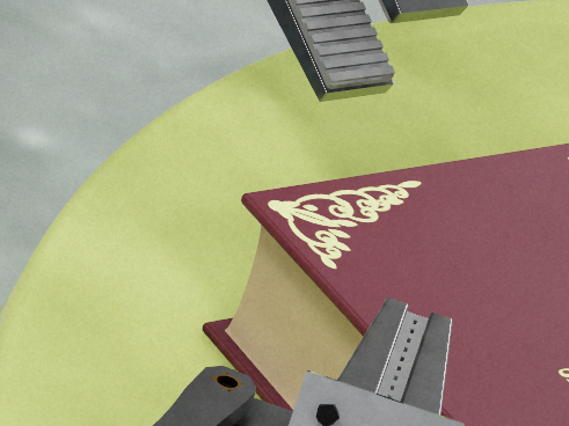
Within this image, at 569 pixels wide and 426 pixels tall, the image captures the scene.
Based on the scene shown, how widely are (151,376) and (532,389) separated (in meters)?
0.101

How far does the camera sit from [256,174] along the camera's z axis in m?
0.816

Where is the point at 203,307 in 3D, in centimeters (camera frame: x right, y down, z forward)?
(-2.1, 2.4, 75.6)

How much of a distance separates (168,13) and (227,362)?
161.8 cm

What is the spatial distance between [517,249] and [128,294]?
0.102 m

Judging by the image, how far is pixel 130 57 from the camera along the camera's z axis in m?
2.272

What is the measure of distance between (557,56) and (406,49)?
5.3 cm

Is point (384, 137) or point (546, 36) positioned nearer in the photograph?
point (384, 137)

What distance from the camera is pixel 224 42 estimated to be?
2.327 m

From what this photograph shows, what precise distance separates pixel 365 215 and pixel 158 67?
1549mm

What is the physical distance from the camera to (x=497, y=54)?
0.908 m

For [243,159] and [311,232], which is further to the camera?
[243,159]

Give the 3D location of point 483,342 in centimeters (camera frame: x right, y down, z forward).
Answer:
(4.8, 3.1, 69.6)

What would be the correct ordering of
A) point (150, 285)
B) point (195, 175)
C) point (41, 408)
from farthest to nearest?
point (195, 175), point (150, 285), point (41, 408)

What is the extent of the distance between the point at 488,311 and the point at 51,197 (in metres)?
1.394

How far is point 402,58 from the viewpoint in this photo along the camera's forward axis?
2.923 ft

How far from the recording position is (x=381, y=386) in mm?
567

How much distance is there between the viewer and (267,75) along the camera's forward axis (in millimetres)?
862

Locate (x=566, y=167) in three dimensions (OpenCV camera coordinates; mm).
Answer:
(75, -12, 773)

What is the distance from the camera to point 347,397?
472mm

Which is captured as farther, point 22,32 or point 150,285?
point 22,32

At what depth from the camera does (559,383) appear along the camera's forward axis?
27.13 inches

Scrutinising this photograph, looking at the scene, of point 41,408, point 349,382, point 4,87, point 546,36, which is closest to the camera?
point 349,382
